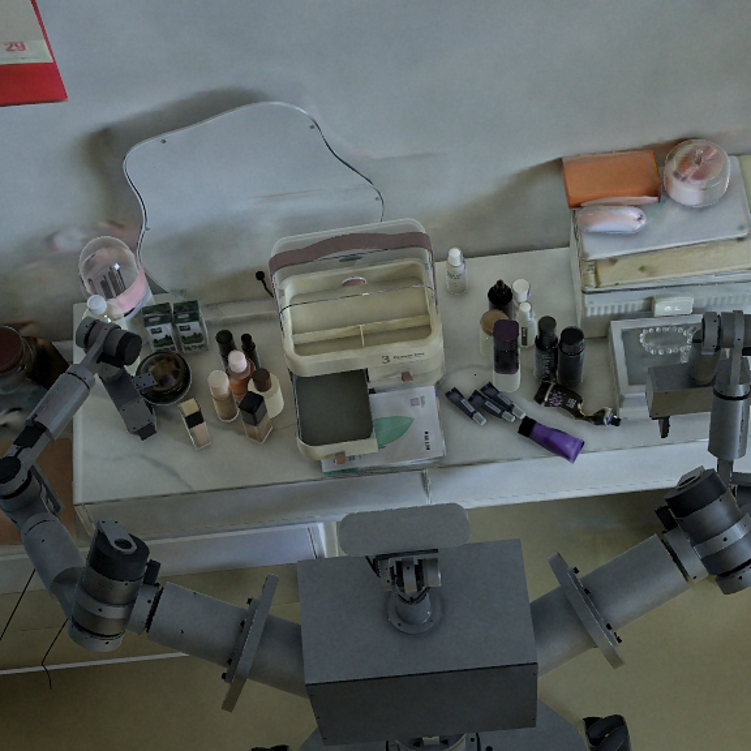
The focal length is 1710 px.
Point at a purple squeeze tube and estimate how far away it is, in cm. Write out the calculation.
Position in the image: (570, 443)
Edge pixels: (532, 427), (578, 453)
Apparent span = sqrt((578 - 532)**2 + (453 - 427)**2) = 53 px
True span ~ 8.7 cm
Distance from the camera = focal length * true span / apparent span = 1710 * 8.7 / 53 = 280.7 cm
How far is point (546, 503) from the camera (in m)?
3.57
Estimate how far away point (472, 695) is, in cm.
217.4
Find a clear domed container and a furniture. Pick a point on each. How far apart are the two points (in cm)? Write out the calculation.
Clear domed container: pixel (110, 260), depth ~ 282.7 cm
Furniture: pixel (196, 507), depth ~ 290.4 cm
Gap across the image ~ 43.9 cm
Depth gap = 290.4 - 282.7 = 7.7 cm
Distance = sqrt(gap across the image**2 + depth gap**2) = sqrt(43.9**2 + 7.7**2) = 44.6 cm
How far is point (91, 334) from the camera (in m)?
2.62
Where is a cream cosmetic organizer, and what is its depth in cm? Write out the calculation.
Position in the image: (339, 321)
Edge pixels: (284, 355), (441, 330)
Apparent span = sqrt((441 - 284)**2 + (355 - 330)**2) = 159 px
True span ~ 25.9 cm
Distance from the camera = focal length * true span / apparent span = 1710 * 25.9 / 159 = 278.5 cm
